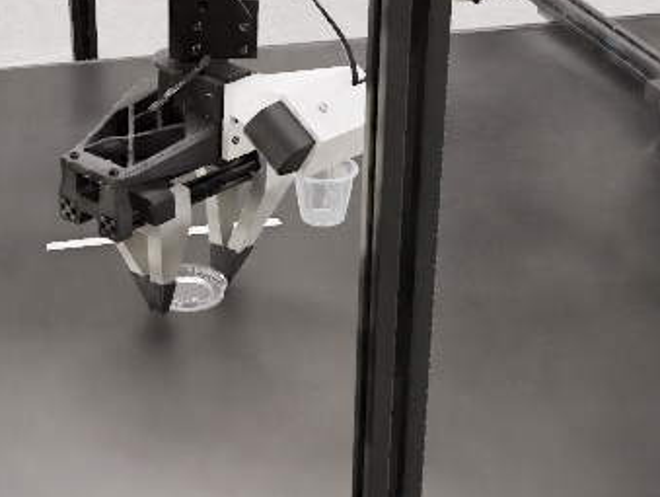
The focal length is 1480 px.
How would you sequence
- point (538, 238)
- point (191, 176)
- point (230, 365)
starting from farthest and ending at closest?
1. point (191, 176)
2. point (538, 238)
3. point (230, 365)

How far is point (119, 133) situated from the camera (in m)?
0.789

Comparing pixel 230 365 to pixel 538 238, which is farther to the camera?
pixel 538 238

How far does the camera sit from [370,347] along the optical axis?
0.488m

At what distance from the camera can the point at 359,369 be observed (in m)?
0.504

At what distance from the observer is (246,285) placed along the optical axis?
86.3 cm

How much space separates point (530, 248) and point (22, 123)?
394 millimetres

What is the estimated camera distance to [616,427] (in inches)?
29.13

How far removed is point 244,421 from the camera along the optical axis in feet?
2.413

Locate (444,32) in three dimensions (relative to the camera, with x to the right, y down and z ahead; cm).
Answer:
(3.4, -6.4, 44.0)

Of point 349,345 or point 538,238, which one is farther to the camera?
point 538,238

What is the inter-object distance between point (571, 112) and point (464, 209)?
0.197 metres

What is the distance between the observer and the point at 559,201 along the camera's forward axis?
0.976 metres

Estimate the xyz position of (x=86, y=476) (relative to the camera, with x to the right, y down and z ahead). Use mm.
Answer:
(-115, 107, 691)

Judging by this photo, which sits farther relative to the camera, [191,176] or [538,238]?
[191,176]

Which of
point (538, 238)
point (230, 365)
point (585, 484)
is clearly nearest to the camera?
point (585, 484)

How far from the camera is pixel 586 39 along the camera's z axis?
1.255 meters

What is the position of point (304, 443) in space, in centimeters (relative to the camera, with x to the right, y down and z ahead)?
(-1.2, 9.5, 72.0)

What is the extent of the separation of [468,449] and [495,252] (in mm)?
215

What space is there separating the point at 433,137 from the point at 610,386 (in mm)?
355

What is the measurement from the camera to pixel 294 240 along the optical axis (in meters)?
0.917

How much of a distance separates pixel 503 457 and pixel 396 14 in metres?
0.334

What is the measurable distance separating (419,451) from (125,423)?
26.0 centimetres
